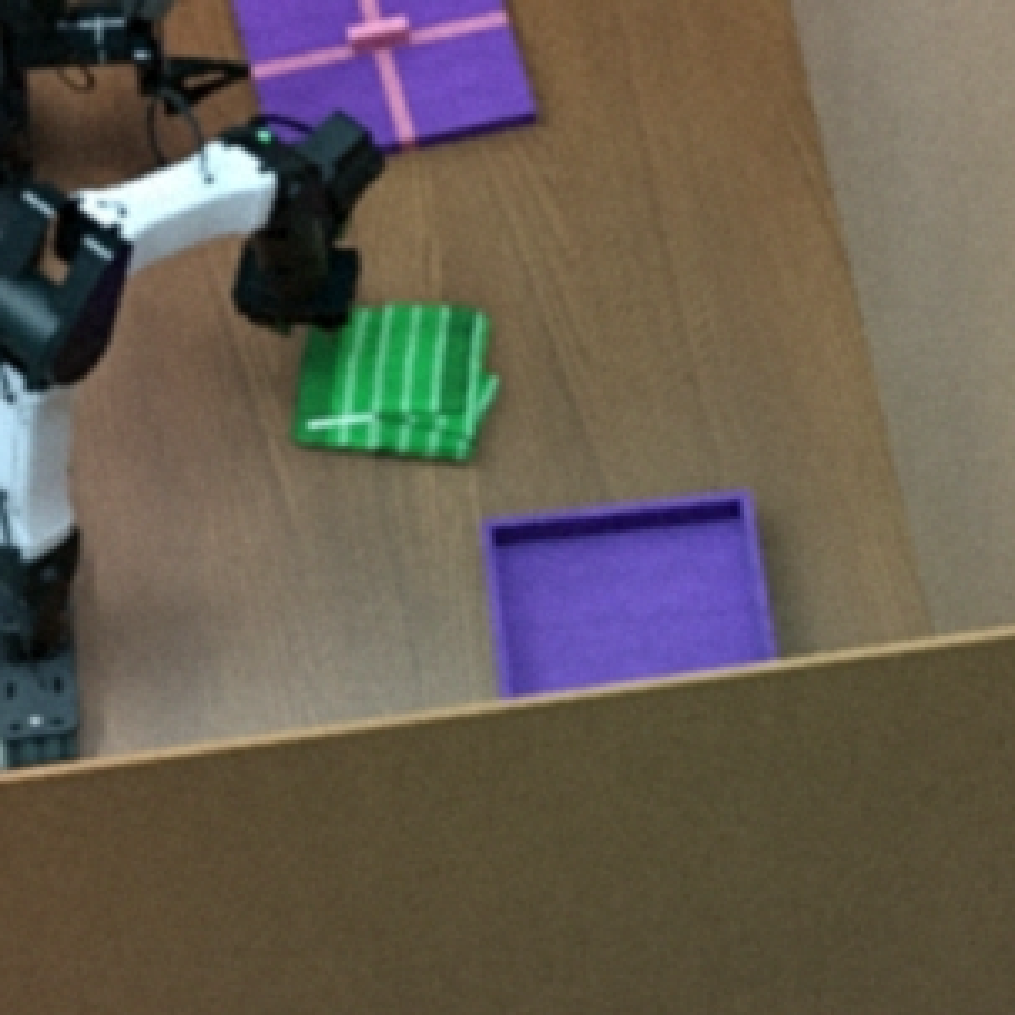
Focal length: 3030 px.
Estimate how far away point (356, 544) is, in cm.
266.0
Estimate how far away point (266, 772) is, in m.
1.716
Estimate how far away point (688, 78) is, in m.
2.892
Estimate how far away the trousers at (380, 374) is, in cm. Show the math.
True size ≈ 17.7 cm
Endpoints: (301, 367), (498, 385)
Size in the image = √((498 − 301)² + (385 − 367)²) = 198 px
Depth = focal length × true size / size in the image = 3030 × 17.7 / 198 = 270.9 cm
